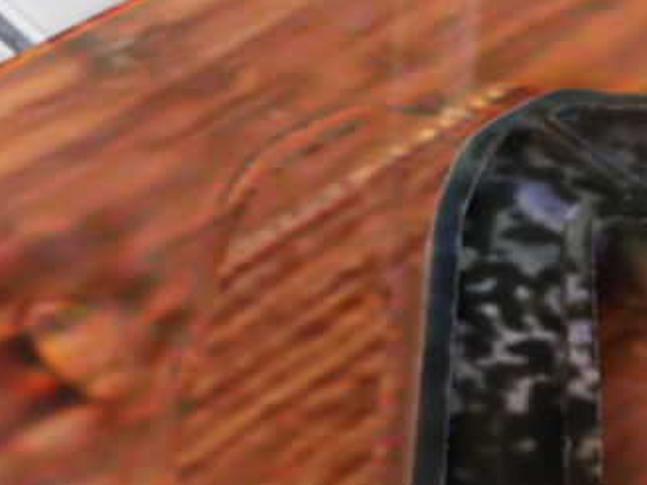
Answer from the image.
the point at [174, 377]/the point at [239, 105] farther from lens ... The point at [239, 105]
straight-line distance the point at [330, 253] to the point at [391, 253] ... 14 mm
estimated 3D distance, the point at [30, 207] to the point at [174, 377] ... 63 mm
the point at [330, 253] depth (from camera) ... 382 mm
